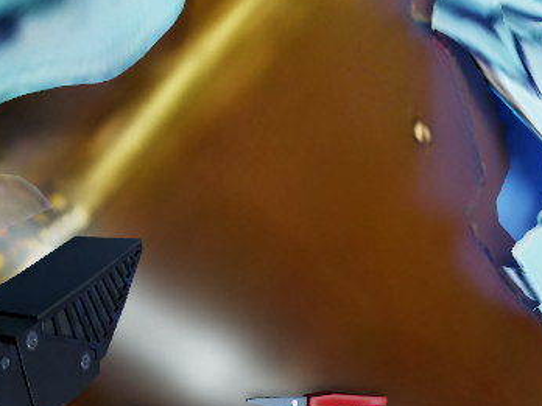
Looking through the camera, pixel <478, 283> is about 425 millimeters away.
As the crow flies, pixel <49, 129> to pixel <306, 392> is 219 millimeters.
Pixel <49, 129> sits 272 millimeters from the camera.
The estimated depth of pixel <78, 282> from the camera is 152 millimeters.
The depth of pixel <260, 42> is 335 millimeters.
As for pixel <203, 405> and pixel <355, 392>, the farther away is pixel <355, 392>.
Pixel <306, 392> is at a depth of 342 millimeters.
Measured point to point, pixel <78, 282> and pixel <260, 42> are 225 millimeters apart.
